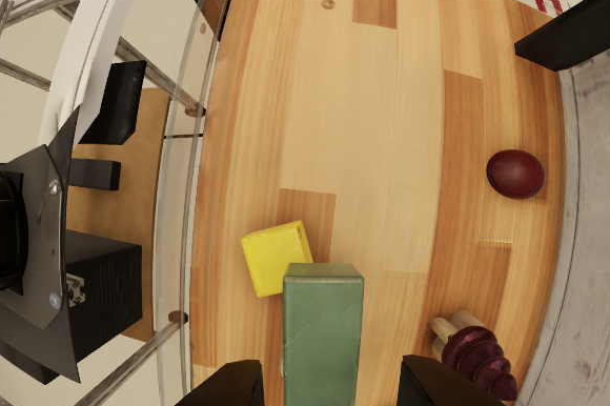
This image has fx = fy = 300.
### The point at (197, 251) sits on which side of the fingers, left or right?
left

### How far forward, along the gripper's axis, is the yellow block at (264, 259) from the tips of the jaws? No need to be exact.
5 cm

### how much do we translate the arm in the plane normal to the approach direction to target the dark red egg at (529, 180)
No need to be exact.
12 cm right, 7 cm up

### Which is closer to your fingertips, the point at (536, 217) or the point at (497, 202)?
the point at (497, 202)

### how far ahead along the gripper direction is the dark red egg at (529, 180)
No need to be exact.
6 cm

